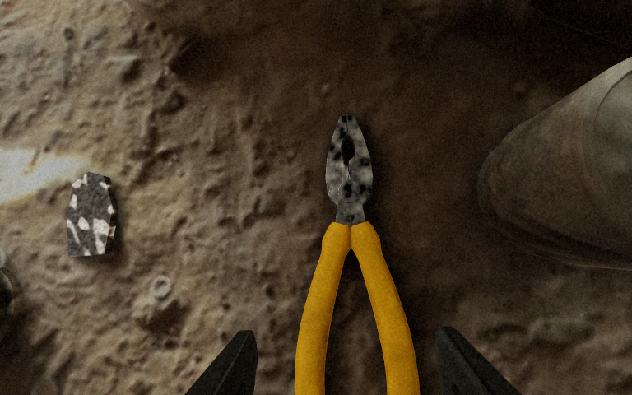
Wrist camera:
Pixel [597, 188] and the yellow handled pliers located at [358, 187]: which is further from the camera?
yellow handled pliers located at [358, 187]
distance from camera to pixel [622, 38] (millimeters)? Leave out the unit.
141
Which is nearer to us in this shot, pixel [363, 202] or pixel [441, 353]?
pixel [441, 353]
Is pixel [403, 324] nearer to the camera than pixel [541, 163], or the other way round?
pixel [541, 163]
How far back from the lens is pixel [405, 380] (millimeters)? Leave out the unit.
129
